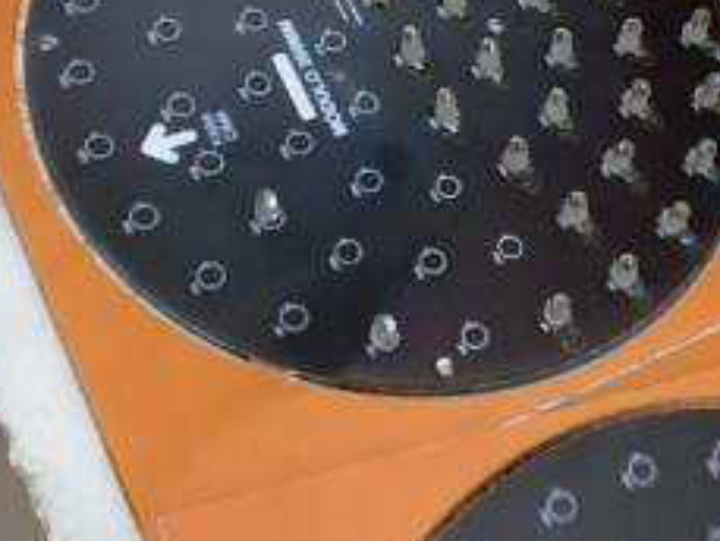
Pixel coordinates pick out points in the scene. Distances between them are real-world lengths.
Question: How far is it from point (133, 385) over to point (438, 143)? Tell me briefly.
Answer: About 95 mm.

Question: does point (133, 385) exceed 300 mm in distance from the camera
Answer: no

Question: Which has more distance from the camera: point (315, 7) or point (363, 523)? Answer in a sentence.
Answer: The farther one is point (315, 7).

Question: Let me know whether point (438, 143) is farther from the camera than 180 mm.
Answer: yes

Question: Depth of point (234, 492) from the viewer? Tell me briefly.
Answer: Estimated at 196 mm.

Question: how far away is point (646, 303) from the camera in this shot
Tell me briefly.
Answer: 218 mm or so.

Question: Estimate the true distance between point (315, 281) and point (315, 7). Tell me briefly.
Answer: Close to 79 mm.

